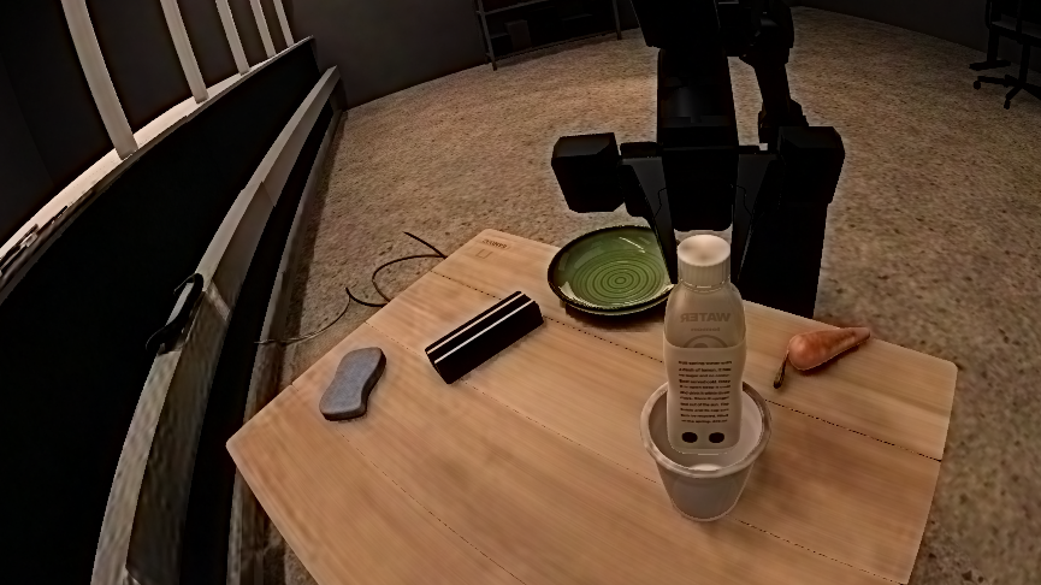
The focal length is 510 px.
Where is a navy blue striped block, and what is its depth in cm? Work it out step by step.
Location: (500, 325)
Endpoints: (434, 368), (535, 303)
Size in pixels = sqrt((535 - 434)**2 + (368 - 303)**2) = 120 px
Physical size ~ 15.9 cm
Depth = focal length * physical size / size in pixels = 510 * 15.9 / 120 = 67.6 cm
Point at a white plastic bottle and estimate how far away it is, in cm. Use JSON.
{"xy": [704, 334], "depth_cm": 29.8}
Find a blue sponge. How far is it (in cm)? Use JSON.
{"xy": [339, 395], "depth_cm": 61.3}
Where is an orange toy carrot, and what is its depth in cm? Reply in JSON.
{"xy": [800, 353], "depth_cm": 53.6}
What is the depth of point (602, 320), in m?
0.682
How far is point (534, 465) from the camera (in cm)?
51.7
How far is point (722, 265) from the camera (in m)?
0.281
